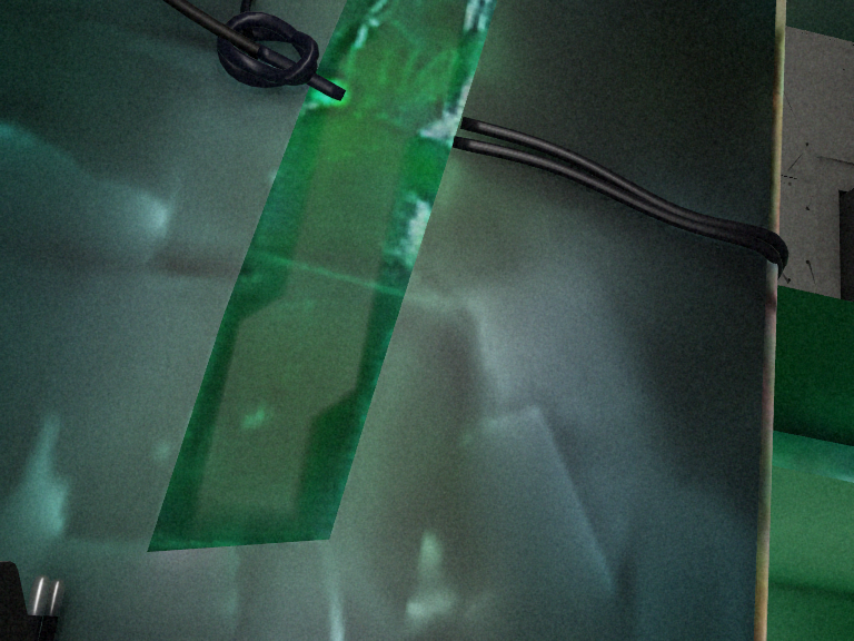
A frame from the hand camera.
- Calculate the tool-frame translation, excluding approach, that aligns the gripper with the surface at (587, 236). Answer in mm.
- Right: 50 millimetres and down: 30 millimetres
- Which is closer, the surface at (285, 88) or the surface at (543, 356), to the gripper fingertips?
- The surface at (543, 356)
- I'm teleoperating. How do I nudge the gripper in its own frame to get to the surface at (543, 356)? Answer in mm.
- Right: 33 millimetres, down: 59 millimetres and forward: 182 millimetres
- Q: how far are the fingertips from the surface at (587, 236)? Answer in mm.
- Approx. 220 millimetres
